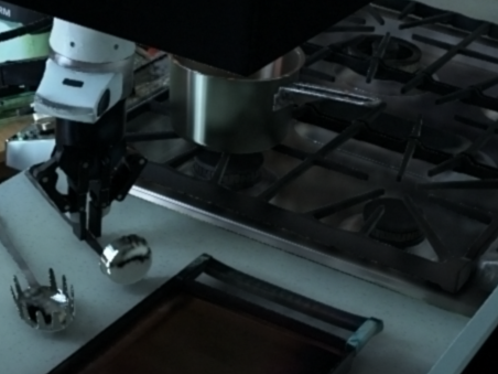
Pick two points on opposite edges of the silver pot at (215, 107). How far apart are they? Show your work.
Real size ≈ 25.6 cm
Opposite edges: (169, 105), (371, 94)
Size in the image = √((371 − 169)² + (105 − 94)²) = 202 px
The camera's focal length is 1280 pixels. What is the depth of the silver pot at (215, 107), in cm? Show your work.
Distance = focal length × real size / size in the image = 1280 × 25.6 / 202 = 162.2 cm
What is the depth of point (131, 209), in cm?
152.2
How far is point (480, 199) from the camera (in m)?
1.704
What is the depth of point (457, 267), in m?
1.392
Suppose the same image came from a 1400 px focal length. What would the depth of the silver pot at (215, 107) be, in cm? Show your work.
Distance = focal length × real size / size in the image = 1400 × 25.6 / 202 = 177.4 cm
